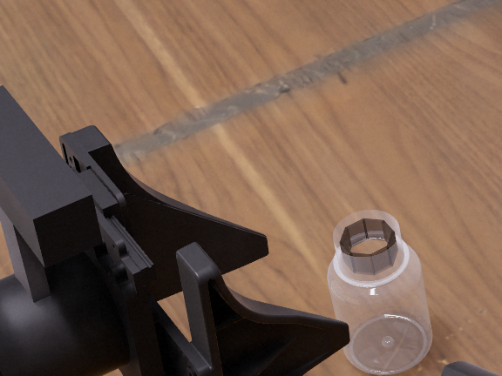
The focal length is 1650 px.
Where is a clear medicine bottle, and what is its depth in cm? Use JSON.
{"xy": [389, 287], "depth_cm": 77.6}
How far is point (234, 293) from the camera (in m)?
0.702
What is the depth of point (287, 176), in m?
0.936
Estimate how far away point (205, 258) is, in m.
0.670
